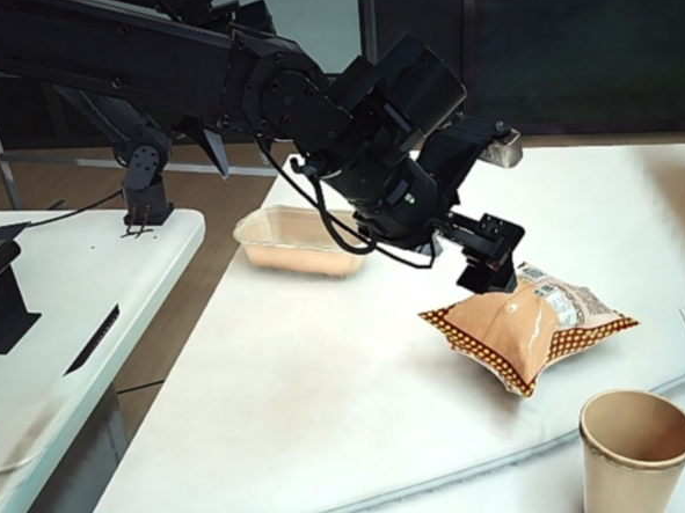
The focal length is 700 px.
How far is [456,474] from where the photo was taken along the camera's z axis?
577mm

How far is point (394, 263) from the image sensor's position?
0.912 meters

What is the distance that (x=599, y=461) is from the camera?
475 millimetres

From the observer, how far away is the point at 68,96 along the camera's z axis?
38.17 inches

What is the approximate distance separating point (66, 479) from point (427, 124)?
0.753 metres

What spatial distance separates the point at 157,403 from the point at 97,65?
0.384 m

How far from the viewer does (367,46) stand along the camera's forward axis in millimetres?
1970

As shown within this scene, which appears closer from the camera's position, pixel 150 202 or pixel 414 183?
pixel 414 183

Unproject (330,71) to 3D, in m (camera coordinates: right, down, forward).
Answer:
(-0.033, -0.537, 2.050)

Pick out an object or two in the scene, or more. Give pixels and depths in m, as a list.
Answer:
- tan paper cup (626,498): 0.476 m

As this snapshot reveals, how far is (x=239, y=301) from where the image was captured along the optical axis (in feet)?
2.826

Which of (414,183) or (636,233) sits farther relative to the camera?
(636,233)

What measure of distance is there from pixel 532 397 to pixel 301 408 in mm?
223

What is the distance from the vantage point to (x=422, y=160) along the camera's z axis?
572 mm

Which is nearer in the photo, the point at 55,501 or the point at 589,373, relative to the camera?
the point at 589,373

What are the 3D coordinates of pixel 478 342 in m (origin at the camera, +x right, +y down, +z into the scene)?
(0.130, 0.082, 0.665)

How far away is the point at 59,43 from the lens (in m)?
0.417

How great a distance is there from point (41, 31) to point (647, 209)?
2.755 feet
